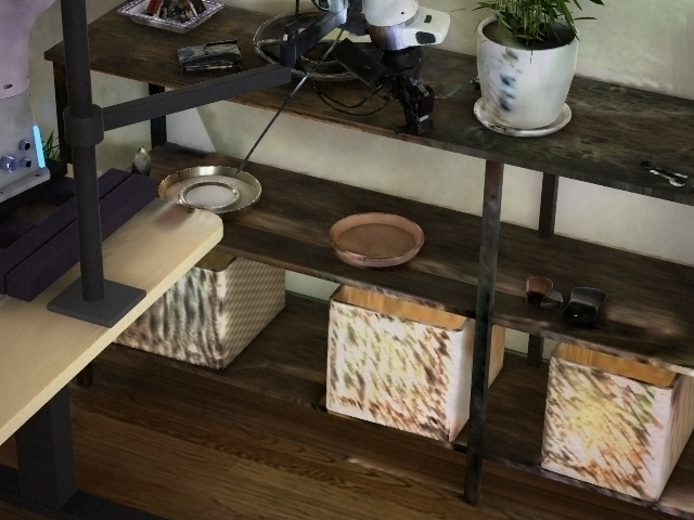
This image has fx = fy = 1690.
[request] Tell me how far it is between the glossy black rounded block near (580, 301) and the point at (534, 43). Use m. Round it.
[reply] 0.5 m
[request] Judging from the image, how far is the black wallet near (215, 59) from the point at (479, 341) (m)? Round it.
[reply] 0.7 m
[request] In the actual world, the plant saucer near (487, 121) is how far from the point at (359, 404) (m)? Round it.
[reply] 0.7 m
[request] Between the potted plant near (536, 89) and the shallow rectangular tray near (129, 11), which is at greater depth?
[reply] The shallow rectangular tray
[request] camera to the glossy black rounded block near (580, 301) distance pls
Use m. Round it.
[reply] 3.0 m
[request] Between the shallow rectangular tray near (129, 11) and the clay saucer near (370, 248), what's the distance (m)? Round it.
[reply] 0.7 m
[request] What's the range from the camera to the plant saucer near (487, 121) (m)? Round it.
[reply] 2.9 m
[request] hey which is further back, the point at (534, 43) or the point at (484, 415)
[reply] The point at (484, 415)
